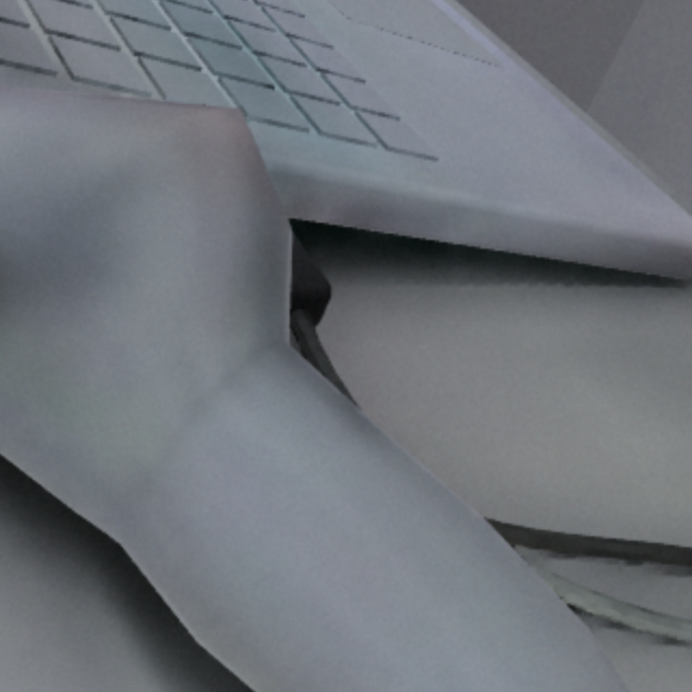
Distance of pixel (301, 654) from camera < 60 mm? No.
does pixel (221, 230) exceed 300 mm in distance from the camera No.
Is the camera more than 50 mm away from pixel (394, 634)? Yes.
How far away does pixel (472, 565) sit from the point where this was shot? Give it in millimetres. Leave out the unit. 118
what is distance of pixel (241, 571) to the camera
Give it in millimetres. Leave out the unit. 120
